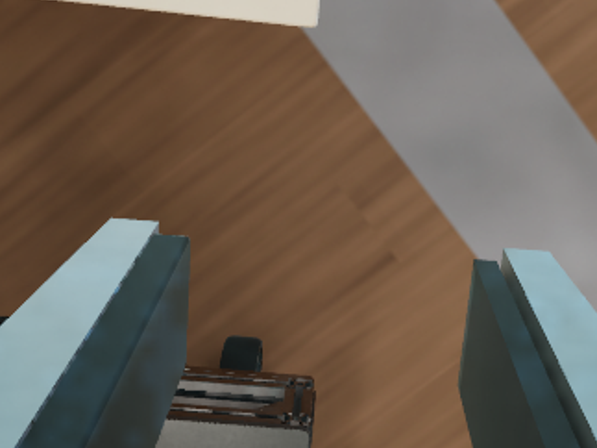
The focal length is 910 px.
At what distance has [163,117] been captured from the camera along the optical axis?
1.207 meters

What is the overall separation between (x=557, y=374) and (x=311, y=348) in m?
1.217

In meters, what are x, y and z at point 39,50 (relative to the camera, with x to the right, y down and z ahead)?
(-0.332, -0.223, 1.197)

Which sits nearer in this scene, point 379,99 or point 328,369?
point 379,99

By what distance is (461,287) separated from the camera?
1.236 meters

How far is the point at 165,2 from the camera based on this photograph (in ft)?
1.478

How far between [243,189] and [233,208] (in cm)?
2.8

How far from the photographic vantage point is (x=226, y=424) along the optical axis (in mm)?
881

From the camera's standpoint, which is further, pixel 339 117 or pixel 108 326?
pixel 339 117

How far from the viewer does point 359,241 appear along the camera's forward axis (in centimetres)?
122.9

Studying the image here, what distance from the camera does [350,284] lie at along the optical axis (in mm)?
1243

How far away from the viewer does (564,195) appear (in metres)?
1.202

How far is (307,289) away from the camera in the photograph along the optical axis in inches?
49.10

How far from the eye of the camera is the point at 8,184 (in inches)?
48.68

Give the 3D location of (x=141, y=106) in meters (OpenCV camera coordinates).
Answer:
(-0.204, -0.154, 1.206)

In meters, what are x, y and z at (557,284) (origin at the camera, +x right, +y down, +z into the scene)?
(0.021, 0.005, 0.071)

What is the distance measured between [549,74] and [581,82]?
43mm

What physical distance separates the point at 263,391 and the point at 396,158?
1.264 feet

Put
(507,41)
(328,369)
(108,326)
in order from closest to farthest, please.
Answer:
(108,326), (507,41), (328,369)

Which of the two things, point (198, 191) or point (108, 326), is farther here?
point (198, 191)

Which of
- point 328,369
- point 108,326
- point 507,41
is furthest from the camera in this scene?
point 328,369

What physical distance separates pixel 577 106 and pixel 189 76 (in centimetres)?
51.3

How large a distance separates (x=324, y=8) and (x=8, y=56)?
411 millimetres
